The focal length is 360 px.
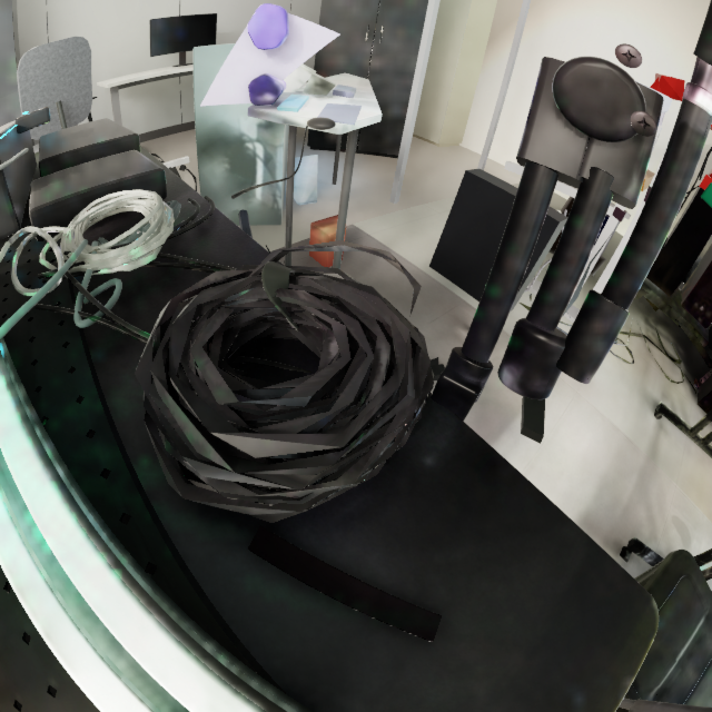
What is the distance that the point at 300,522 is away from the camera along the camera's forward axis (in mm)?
147

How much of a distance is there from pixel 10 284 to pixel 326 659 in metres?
0.355

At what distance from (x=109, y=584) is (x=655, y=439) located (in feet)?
5.557

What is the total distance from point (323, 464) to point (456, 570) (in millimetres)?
81

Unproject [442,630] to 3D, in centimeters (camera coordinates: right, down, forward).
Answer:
(3.6, 11.5, 11.9)

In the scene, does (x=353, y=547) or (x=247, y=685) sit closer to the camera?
(x=247, y=685)

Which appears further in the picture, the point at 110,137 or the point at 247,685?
the point at 110,137

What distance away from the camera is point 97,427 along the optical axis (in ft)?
0.486

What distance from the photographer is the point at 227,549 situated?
134mm

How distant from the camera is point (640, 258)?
0.376 ft

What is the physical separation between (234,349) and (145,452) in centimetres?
7.2

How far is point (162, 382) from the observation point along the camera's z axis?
140 millimetres

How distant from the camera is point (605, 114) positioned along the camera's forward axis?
0.097 m

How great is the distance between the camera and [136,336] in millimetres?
190

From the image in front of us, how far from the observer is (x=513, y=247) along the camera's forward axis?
0.151 meters

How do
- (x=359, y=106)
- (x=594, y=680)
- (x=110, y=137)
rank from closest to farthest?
(x=594, y=680) < (x=110, y=137) < (x=359, y=106)

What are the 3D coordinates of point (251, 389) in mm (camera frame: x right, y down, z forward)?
(-43, 14, 147)
